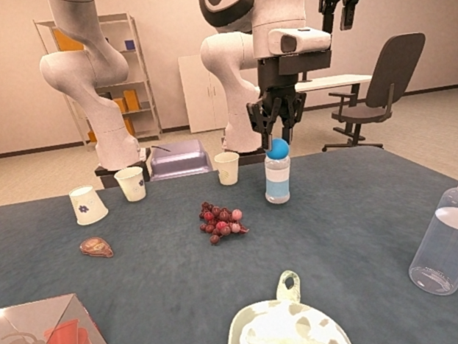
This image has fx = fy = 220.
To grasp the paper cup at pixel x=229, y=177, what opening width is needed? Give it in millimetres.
63 mm
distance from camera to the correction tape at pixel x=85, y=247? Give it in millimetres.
481 mm
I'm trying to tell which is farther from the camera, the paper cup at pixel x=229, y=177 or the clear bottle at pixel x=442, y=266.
The paper cup
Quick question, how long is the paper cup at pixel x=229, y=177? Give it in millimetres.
102 mm
